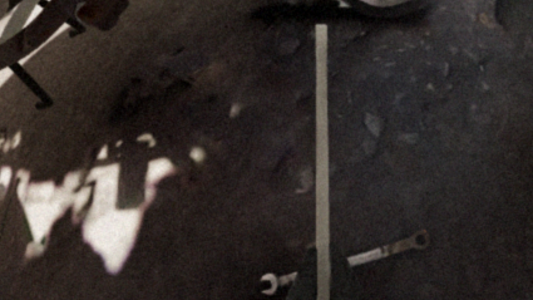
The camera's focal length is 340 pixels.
<question>what's the forward distance to the spanner @ (396, 246) from the fingertips along the gripper's pointing direction
Give it in cm. Number only.</question>
<answer>11.8</answer>
<question>Say whether the arm needs to shift left or right to align with the spanner @ (396, 246).</question>
<answer>right</answer>
